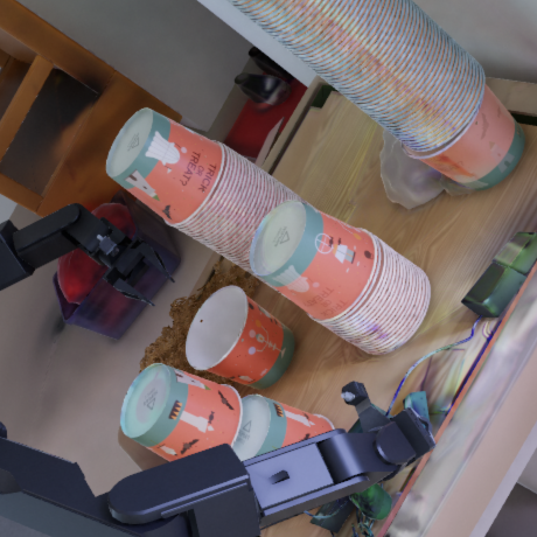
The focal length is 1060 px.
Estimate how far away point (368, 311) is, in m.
1.645
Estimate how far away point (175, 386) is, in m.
1.650
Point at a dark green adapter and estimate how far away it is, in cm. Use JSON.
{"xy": [488, 294], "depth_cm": 154.9}
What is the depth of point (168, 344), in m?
2.136
